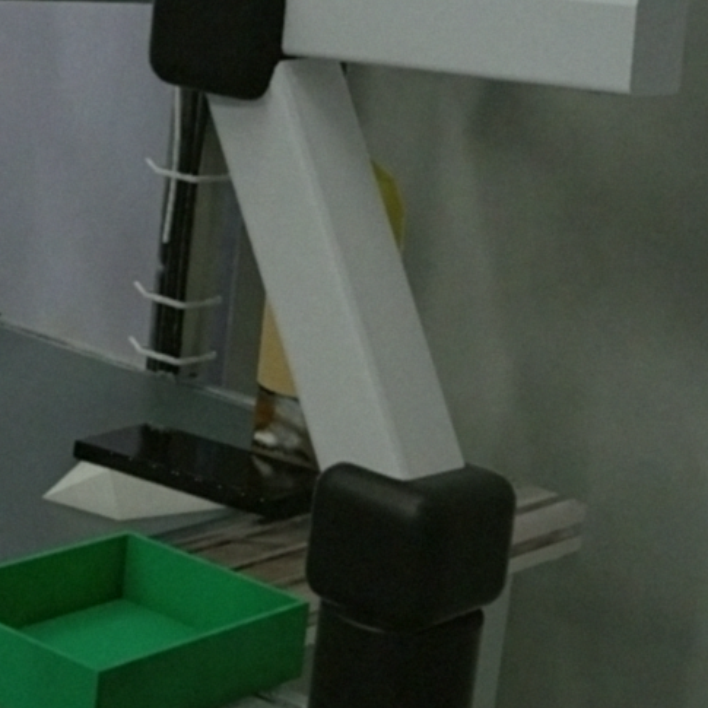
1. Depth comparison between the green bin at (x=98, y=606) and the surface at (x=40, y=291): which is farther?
The surface at (x=40, y=291) is the farther one.
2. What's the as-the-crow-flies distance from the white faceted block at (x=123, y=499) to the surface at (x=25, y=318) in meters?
Approximately 0.5 m.
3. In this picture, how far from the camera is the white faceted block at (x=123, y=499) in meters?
1.1 m, roughly.
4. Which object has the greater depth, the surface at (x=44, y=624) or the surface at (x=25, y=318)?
I think the surface at (x=25, y=318).
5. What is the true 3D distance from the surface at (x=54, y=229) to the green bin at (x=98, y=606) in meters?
approx 0.6 m
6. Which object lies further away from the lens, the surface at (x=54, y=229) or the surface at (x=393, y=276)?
The surface at (x=54, y=229) is the more distant one.
